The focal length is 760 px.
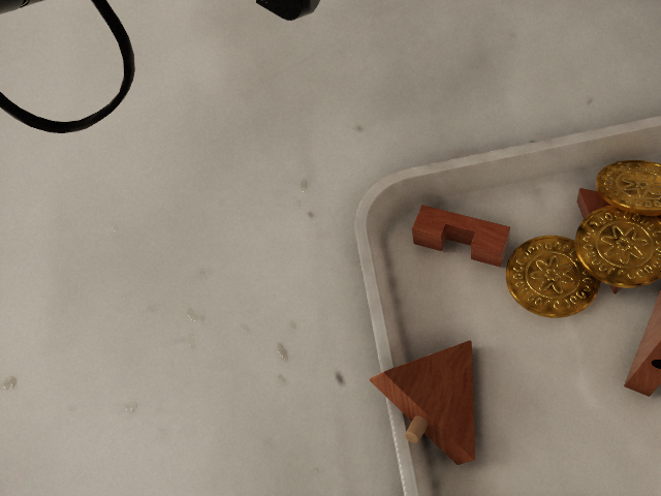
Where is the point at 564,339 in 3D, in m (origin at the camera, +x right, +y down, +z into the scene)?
(0.085, 0.033, 0.278)

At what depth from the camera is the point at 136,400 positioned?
0.297 m

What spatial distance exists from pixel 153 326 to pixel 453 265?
12.4 centimetres

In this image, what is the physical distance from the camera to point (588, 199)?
0.971 ft

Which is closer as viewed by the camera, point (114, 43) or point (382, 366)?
point (382, 366)

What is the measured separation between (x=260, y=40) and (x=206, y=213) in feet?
0.343

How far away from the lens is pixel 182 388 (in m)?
0.296

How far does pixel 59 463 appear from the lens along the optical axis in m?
0.289

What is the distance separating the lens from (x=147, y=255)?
33.1cm

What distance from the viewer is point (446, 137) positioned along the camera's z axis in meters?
0.338

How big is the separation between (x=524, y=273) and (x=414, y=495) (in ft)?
0.317

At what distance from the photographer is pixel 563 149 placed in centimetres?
30.5

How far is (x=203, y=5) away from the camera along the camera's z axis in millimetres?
408

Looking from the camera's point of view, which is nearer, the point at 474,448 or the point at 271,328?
the point at 474,448

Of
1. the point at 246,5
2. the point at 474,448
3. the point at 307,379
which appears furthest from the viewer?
the point at 246,5

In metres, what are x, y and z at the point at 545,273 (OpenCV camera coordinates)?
(0.082, 0.010, 0.290)

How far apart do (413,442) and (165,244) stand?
0.144 metres
